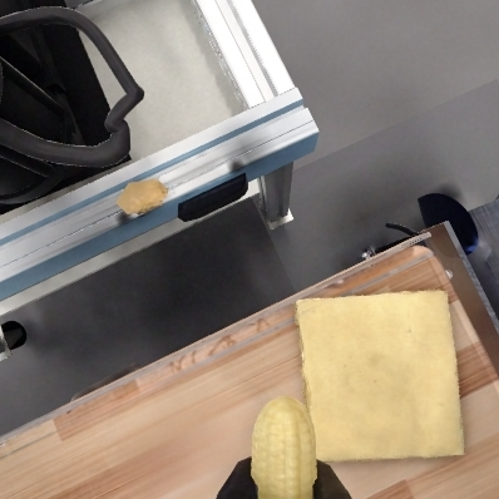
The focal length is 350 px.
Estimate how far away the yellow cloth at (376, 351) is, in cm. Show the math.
Physical span ~ 11.0 cm
Endpoints: (371, 293), (386, 458)
Span in the image = sqrt((386 - 371)**2 + (458 - 293)**2) = 166 px
Depth = focal length * physical span / span in the image = 350 * 11.0 / 166 = 23.2 cm
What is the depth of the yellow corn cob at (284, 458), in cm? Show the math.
Physical span ~ 3.1 cm
Endpoints: (252, 458), (315, 458)
Span in the image = 315 - 252 = 63 px
Depth = focal length * physical span / span in the image = 350 * 3.1 / 63 = 17.2 cm
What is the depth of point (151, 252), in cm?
78.4
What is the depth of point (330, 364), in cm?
24.0
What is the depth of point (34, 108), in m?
0.211
